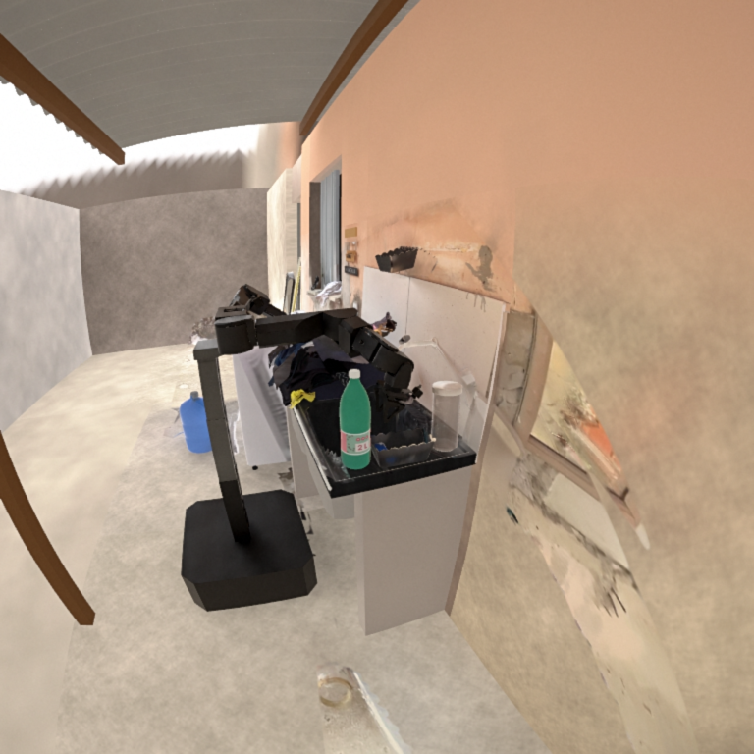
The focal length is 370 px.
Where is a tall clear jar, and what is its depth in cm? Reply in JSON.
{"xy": [449, 426], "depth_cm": 112.2}
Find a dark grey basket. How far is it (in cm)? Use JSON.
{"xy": [418, 448], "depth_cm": 106.8}
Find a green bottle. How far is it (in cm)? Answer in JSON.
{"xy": [360, 412], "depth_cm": 99.0}
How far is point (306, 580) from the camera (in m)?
1.451
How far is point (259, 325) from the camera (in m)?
1.113
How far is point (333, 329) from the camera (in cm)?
119.6
